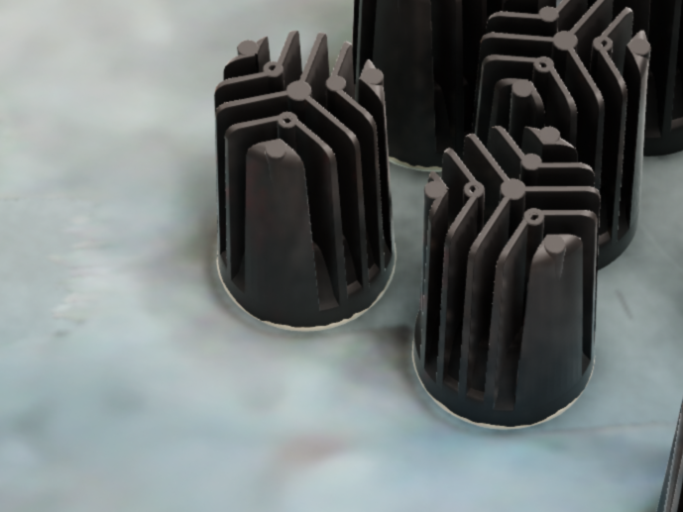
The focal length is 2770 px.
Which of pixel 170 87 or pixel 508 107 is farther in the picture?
pixel 170 87

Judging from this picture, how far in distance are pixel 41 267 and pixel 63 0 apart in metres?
0.10

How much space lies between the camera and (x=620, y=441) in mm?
737

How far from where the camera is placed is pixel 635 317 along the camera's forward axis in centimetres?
75.9

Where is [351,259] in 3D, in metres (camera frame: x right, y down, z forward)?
(0.003, 0.001, 0.746)

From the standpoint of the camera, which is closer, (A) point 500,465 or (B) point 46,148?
(A) point 500,465

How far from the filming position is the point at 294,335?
758mm

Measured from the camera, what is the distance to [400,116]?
0.77m

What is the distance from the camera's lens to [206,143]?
2.611 ft

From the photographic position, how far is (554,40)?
2.356 feet

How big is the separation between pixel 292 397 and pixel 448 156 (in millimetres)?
89

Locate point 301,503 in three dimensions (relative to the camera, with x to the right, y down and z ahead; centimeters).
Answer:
(-1.0, 6.5, 72.8)

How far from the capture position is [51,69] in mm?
812

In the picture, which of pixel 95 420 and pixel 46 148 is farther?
pixel 46 148

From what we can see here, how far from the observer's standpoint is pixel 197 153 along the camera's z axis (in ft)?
2.60

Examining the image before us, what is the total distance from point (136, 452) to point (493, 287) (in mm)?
107

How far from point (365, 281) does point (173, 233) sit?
6.1 cm
